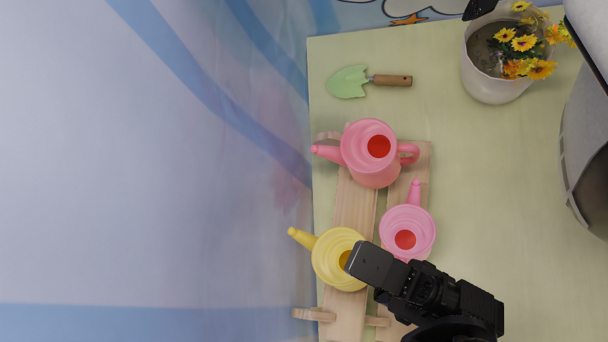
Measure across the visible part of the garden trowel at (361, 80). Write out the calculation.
True size ≈ 17.8 cm
Edge pixels: (326, 85), (404, 75)
Size in pixels = √((404 − 326)² + (85 − 75)²) = 79 px
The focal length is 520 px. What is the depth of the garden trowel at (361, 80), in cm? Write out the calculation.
Distance = focal length × true size ÷ size in pixels = 520 × 17.8 ÷ 79 = 117.2 cm
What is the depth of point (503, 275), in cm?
100.9
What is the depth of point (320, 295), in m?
1.064
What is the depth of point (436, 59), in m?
1.154
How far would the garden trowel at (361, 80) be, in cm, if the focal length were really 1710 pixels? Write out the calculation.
Distance = focal length × true size ÷ size in pixels = 1710 × 17.8 ÷ 79 = 385.3 cm
